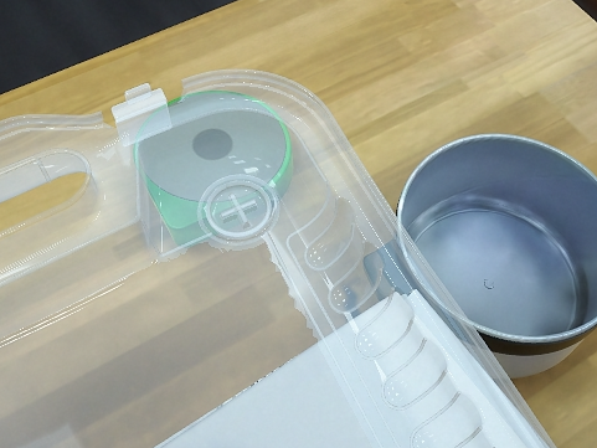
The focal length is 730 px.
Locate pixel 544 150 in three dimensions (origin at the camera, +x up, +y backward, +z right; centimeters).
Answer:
(4.1, -40.7, 13.7)

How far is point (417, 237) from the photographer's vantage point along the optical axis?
0.437 metres

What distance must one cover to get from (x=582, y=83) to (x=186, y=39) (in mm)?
281

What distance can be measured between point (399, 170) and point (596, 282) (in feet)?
0.440

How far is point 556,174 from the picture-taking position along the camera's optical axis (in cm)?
41.4

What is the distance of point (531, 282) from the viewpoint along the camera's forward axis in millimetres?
427

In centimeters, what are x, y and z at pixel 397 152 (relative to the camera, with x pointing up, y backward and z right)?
(4.7, -47.4, 6.4)

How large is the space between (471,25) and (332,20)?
0.103m

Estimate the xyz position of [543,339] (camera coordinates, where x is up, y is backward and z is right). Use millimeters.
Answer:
(-54, -345, 114)

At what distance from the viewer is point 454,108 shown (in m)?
0.495

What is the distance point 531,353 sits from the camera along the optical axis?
35.6 centimetres

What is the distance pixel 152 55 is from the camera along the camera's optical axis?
509 mm

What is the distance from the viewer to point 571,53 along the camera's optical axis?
52.7 centimetres

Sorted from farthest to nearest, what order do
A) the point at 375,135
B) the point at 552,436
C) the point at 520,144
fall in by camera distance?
the point at 375,135 → the point at 520,144 → the point at 552,436

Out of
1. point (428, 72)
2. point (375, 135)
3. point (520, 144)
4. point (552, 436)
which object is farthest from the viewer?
point (428, 72)

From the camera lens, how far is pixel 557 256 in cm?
43.7

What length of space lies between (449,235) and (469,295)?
1.59 inches

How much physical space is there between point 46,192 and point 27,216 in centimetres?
1.9

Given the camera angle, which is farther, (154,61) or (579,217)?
(154,61)

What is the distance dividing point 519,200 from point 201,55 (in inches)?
9.33

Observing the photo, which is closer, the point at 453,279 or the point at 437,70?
the point at 453,279

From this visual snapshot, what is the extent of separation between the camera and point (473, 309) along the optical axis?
0.416m
